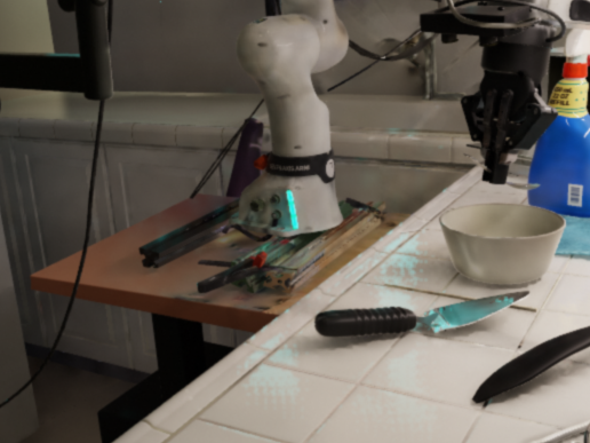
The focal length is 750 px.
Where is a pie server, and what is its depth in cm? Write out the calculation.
Location: (348, 324)
Edges: (315, 328), (502, 309)
Span in the image = sqrt((502 - 315)**2 + (328 - 309)**2) = 188 px
Physical span ~ 19.2 cm
Distance from the camera = focal length * physical span / span in the image = 750 * 19.2 / 188 = 76.6 cm
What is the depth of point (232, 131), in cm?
197.4
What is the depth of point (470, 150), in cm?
166.5
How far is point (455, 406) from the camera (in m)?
0.629
